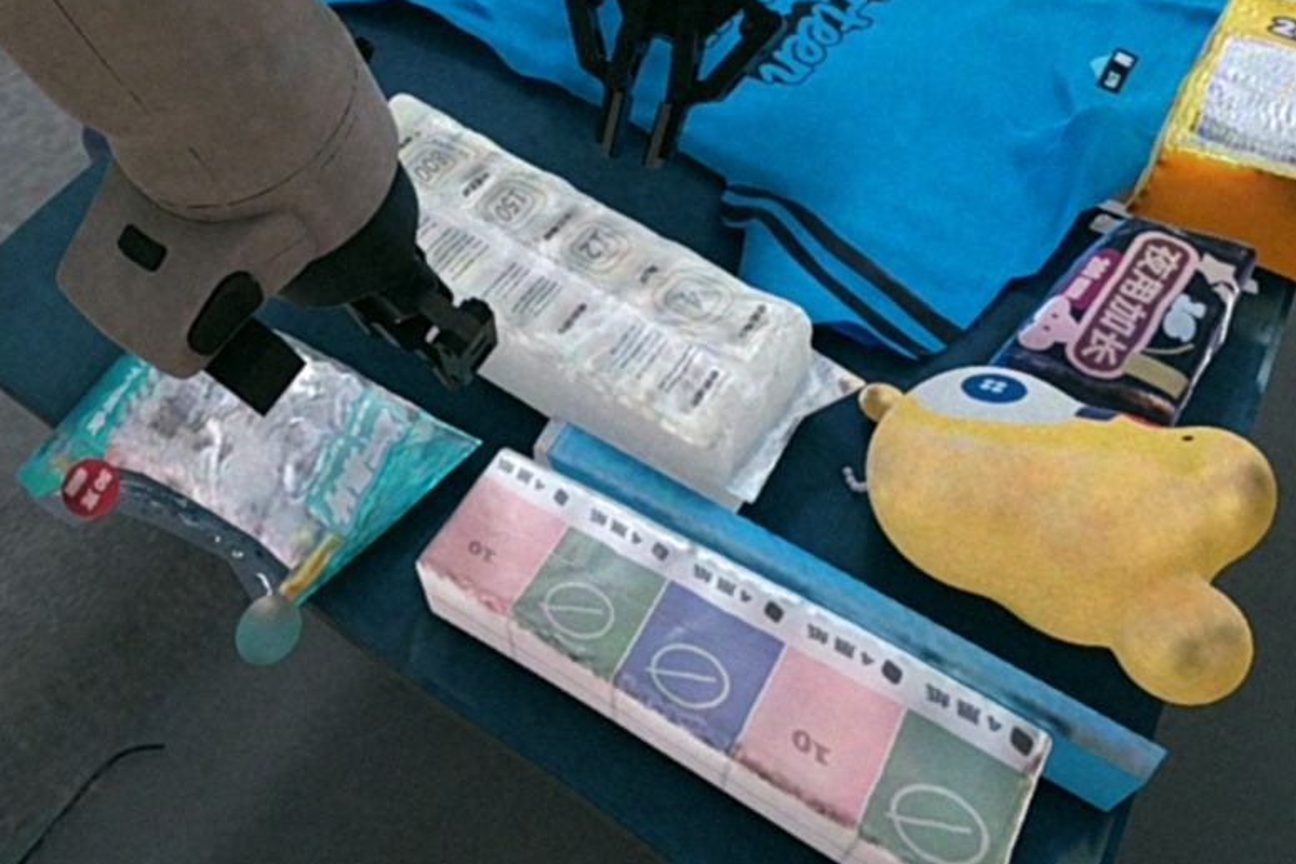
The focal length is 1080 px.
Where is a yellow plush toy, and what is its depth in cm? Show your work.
Location: (973, 504)
Edge pixels: (1028, 623), (1090, 407)
Size in pixels = √((1090 − 1028)² + (623 − 407)²) = 225 px
Real size ≈ 9.9 cm
Distance from the camera = focal length × real size / size in pixels = 1080 × 9.9 / 225 = 47.5 cm
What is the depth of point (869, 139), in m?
0.716
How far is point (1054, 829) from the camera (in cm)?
45.6
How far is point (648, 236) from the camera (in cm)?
59.1
